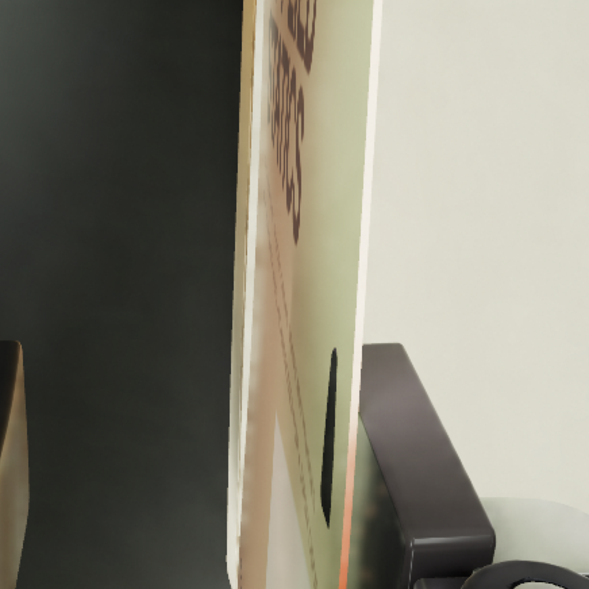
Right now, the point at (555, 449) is 20 centimetres from the gripper tips.
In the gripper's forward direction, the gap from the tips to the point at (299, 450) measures 3 centimetres.
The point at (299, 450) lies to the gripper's right.
